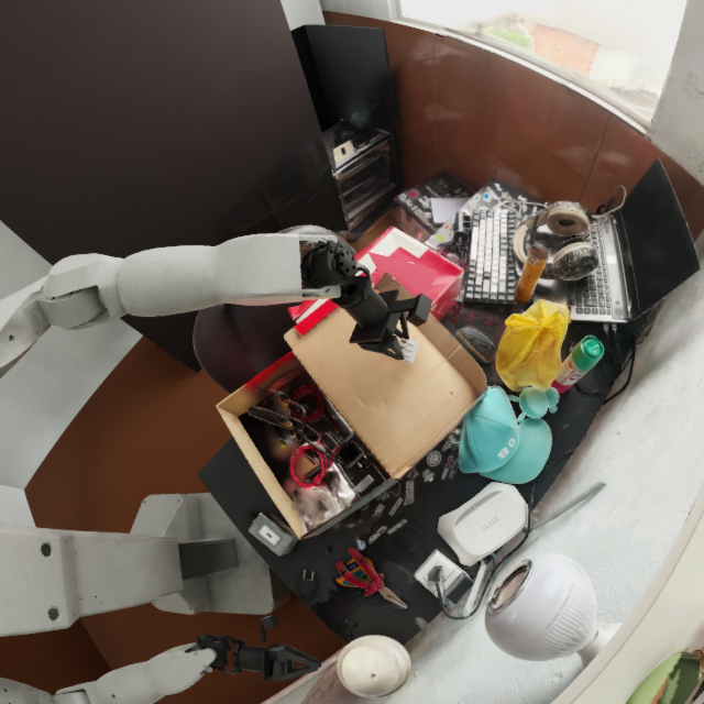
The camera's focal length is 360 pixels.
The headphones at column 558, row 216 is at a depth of 76.4 cm.
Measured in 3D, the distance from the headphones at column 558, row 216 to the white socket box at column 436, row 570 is 85.8 cm.
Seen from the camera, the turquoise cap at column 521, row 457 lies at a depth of 66.0 cm.
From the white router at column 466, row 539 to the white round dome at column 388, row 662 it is 28.9 cm.
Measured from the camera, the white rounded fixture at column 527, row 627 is 19.2 cm away.
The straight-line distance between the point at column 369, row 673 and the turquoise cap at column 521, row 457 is 51.7 cm.
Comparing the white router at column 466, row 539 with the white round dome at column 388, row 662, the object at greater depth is the white router.
